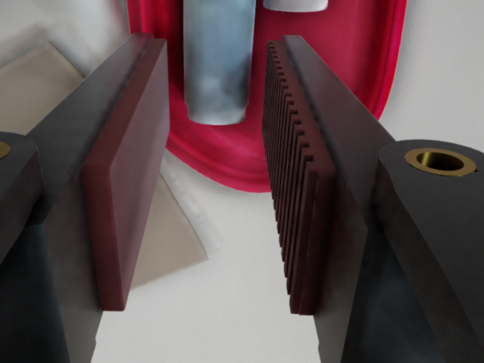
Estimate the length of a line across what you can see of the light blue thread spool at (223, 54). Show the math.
True size ≈ 1.5 cm
Endpoints: (184, 54), (251, 54)
Size in the image = 251 − 184 = 67 px
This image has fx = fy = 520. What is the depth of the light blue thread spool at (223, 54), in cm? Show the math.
Depth = focal length × true size ÷ size in the image = 520 × 1.5 ÷ 67 = 11.6 cm
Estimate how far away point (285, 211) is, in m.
0.08
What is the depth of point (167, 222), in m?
0.15
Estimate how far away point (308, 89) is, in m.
0.08
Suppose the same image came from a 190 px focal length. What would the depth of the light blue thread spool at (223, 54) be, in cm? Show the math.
Depth = focal length × true size ÷ size in the image = 190 × 1.5 ÷ 67 = 4.3 cm
